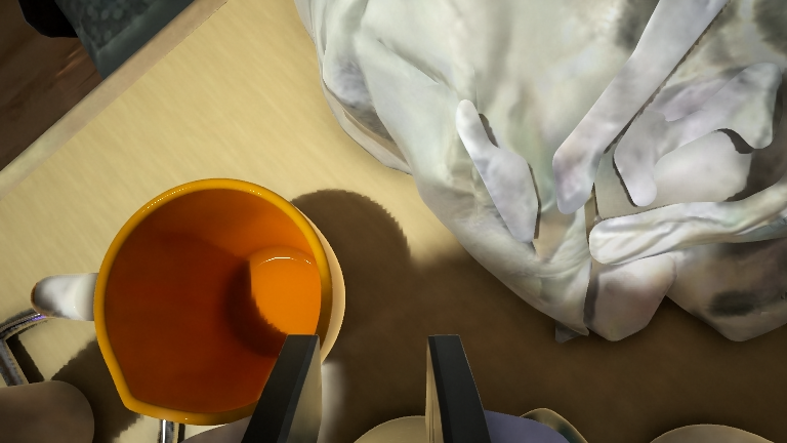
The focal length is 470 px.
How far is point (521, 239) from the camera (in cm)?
14.6
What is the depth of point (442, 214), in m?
0.197
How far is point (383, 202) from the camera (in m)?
0.257
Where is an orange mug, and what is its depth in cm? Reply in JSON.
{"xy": [204, 339], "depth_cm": 21.6}
